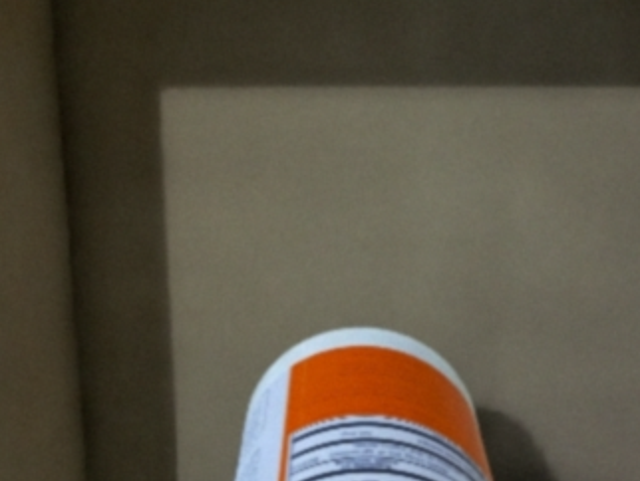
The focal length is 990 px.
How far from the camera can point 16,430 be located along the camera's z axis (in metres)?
0.263

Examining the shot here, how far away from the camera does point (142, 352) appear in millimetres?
324

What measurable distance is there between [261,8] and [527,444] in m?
0.167

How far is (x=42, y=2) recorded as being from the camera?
28.1 cm

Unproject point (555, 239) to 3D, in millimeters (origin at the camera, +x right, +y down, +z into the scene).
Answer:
(74, 0, 310)

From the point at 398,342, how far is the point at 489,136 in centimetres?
11.3

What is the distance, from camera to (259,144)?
302mm

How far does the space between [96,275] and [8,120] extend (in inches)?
2.99

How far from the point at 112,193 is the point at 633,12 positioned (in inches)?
6.53

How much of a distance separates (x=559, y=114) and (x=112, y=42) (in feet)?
0.445

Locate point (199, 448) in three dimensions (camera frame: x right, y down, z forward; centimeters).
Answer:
(-4.0, 6.9, 33.5)

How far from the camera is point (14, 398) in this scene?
0.261 meters

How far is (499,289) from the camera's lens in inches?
12.43

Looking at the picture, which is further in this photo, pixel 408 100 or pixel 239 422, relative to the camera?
pixel 239 422

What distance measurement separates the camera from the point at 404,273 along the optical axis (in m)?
0.315

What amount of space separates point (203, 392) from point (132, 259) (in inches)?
2.00

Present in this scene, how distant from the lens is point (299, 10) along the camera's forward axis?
290 millimetres

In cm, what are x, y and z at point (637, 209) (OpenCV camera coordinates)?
(9.8, -1.0, 30.7)

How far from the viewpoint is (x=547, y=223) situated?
0.309 meters

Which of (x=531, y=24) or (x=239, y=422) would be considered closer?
(x=531, y=24)
